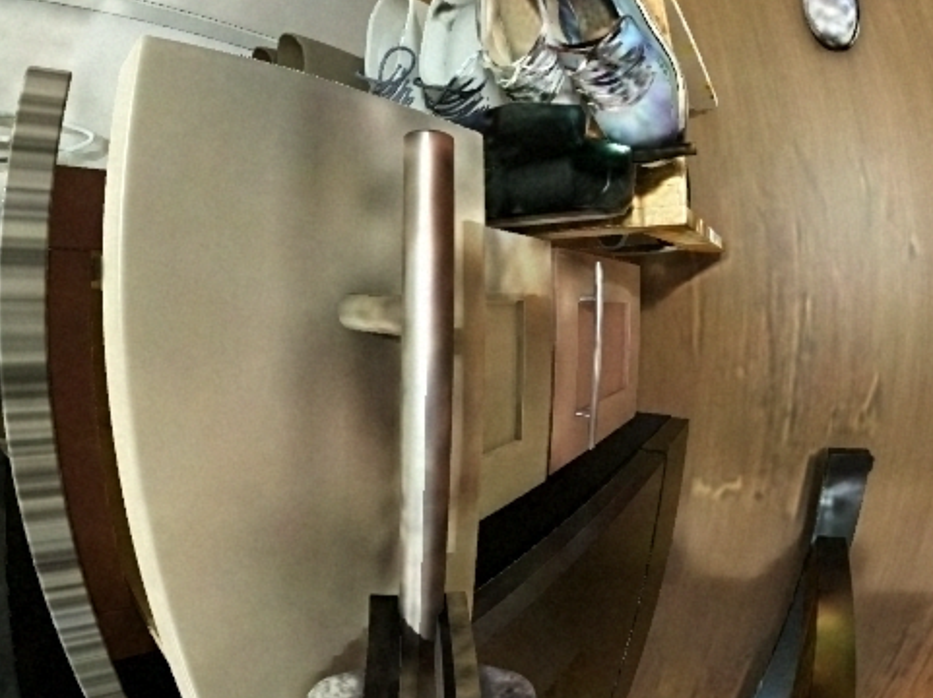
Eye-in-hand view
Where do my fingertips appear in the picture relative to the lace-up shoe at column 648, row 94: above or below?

Below.

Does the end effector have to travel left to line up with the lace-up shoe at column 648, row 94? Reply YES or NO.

NO.

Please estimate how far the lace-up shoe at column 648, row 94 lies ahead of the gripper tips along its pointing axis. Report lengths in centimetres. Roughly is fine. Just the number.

23

